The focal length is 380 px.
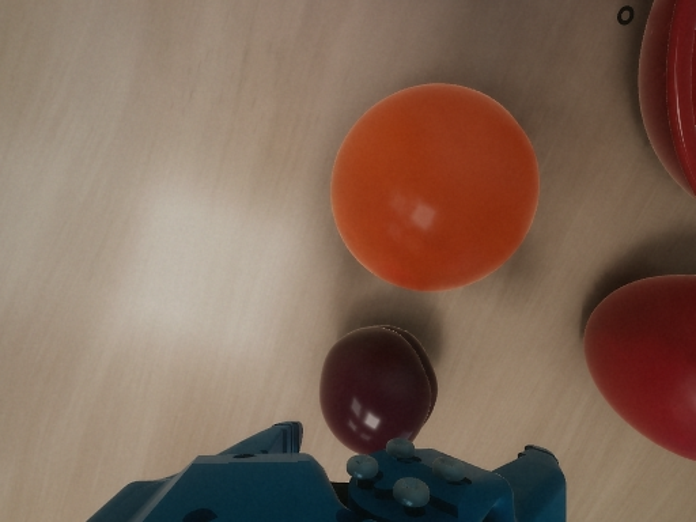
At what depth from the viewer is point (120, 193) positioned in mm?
170

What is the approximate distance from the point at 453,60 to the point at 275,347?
0.156 m

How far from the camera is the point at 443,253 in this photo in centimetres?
11.1

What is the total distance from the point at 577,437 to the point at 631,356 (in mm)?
95

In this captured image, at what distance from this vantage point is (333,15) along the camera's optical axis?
15.4 cm

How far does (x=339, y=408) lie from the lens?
0.495ft

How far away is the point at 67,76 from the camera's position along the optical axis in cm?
15.6

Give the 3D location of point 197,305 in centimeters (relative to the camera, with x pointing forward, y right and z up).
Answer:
(18.6, -7.4, -2.2)

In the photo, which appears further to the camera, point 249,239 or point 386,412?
point 249,239

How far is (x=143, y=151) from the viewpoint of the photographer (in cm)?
16.5

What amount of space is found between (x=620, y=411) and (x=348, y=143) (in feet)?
0.525

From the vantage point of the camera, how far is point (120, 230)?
0.175 m

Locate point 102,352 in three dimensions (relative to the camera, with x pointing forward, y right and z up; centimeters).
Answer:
(19.1, -12.3, -4.6)

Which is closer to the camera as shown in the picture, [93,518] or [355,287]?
[93,518]

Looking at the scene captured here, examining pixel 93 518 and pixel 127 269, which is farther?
pixel 127 269

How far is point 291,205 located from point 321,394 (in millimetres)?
85

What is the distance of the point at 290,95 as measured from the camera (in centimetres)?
16.2
